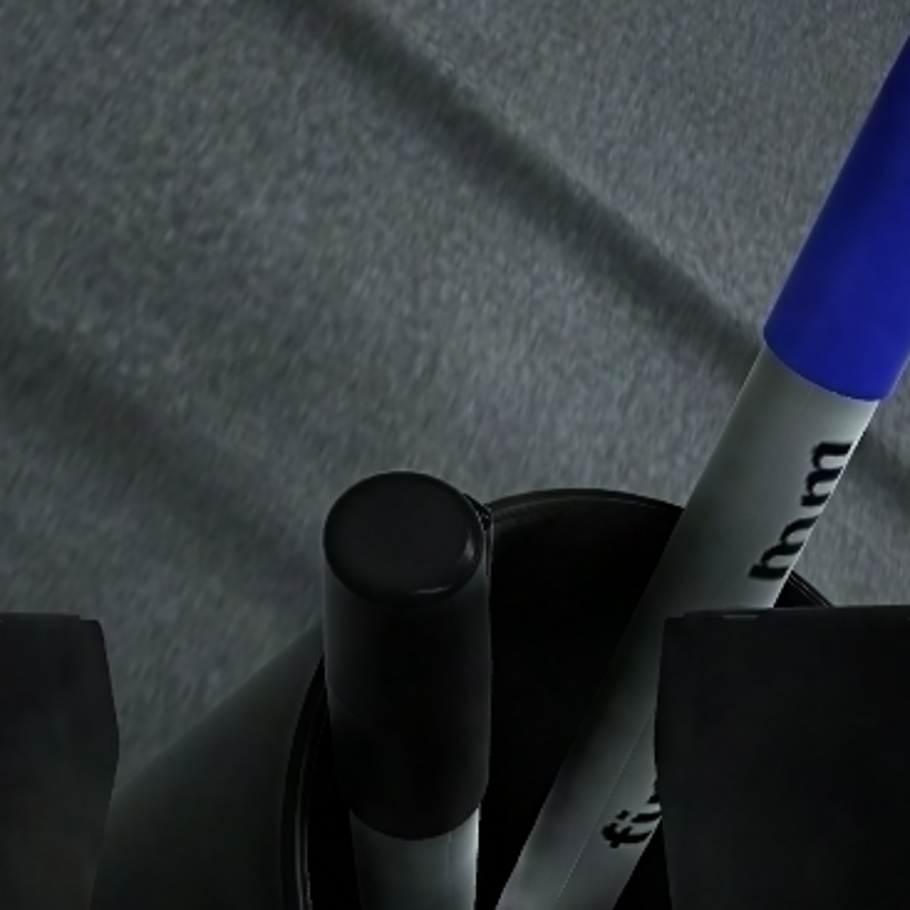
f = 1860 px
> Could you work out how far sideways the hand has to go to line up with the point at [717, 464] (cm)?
My estimate is 3.0 centimeters right.
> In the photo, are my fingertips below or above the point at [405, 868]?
The fingertips appear above the point at [405, 868] in the photo.
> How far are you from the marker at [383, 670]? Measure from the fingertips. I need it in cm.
About 1.3 centimeters from the marker at [383, 670].
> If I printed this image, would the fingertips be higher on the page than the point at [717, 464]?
No.
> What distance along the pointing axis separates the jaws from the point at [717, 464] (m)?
0.057 meters more.
